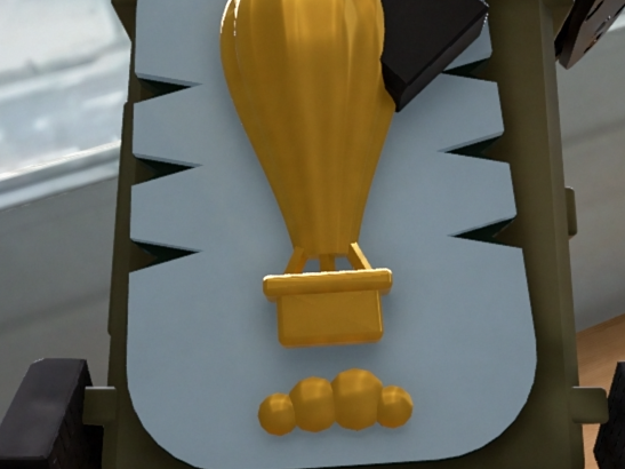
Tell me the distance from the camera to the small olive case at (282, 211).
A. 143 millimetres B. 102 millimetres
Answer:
B
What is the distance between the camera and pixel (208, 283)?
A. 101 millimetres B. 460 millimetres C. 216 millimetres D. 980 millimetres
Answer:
A
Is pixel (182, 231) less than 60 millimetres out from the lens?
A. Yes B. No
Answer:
B
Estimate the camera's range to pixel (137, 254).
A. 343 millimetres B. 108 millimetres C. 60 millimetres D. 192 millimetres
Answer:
B
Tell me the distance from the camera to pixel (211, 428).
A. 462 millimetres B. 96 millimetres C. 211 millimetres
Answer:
B
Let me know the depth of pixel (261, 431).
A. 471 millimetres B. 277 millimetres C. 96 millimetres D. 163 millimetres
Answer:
C
